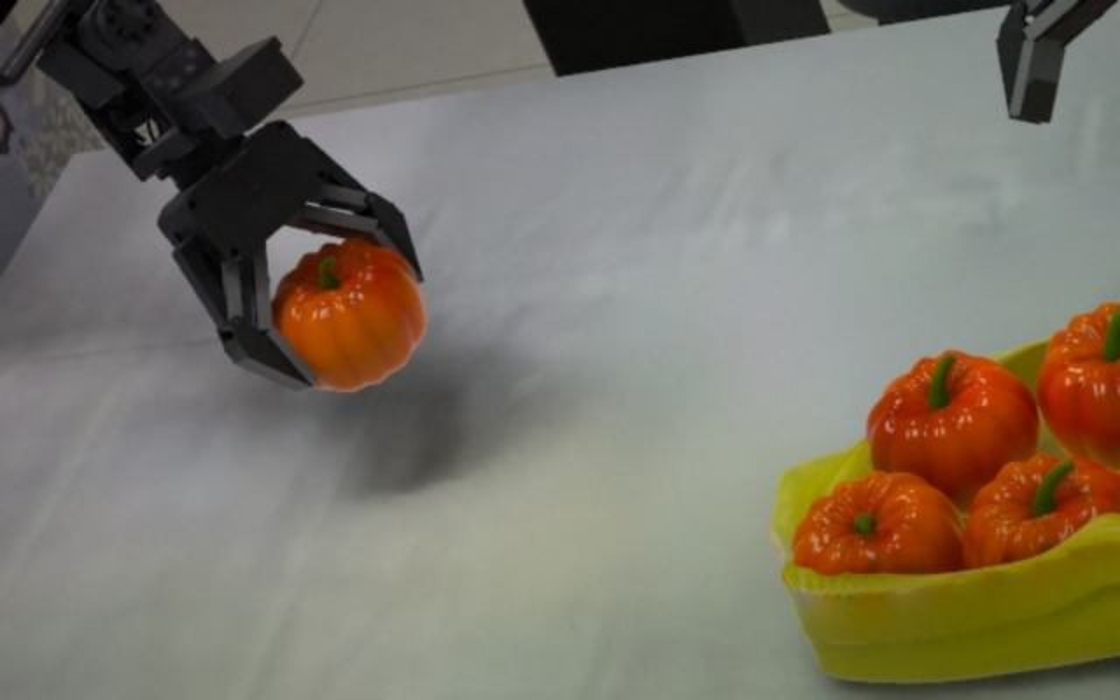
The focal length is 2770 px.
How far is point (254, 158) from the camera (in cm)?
149.6
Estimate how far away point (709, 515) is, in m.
1.465
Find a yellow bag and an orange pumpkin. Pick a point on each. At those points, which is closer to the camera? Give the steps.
Yellow bag: at (1019, 625), depth: about 127.2 cm
Orange pumpkin: at (349, 328), depth: about 149.0 cm
Compare the depths: 127.2 < 149.0
Closer to the camera: yellow bag
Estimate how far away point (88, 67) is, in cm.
148.6
